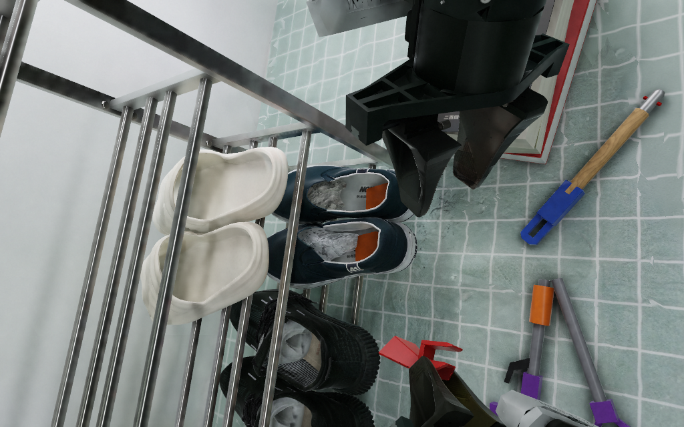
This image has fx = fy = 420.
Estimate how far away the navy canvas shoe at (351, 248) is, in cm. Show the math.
Physical size ≈ 8.1 cm
Edge pixels: (348, 218), (354, 276)
Size in pixels = √((354 − 348)² + (276 − 218)²) = 58 px
Distance from the camera = focal length × physical size / size in pixels = 420 × 8.1 / 58 = 58.7 cm
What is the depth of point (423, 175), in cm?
23.7
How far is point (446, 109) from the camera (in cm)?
20.9
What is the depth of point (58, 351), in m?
0.631
